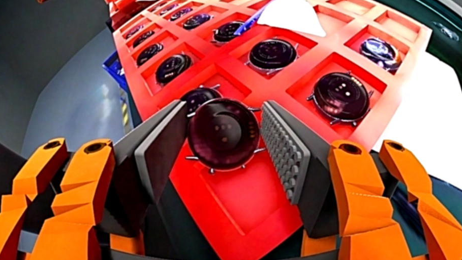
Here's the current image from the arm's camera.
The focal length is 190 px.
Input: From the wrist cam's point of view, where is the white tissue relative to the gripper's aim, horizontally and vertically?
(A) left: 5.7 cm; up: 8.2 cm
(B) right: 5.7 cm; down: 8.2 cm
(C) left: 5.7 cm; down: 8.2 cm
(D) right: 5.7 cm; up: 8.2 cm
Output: D
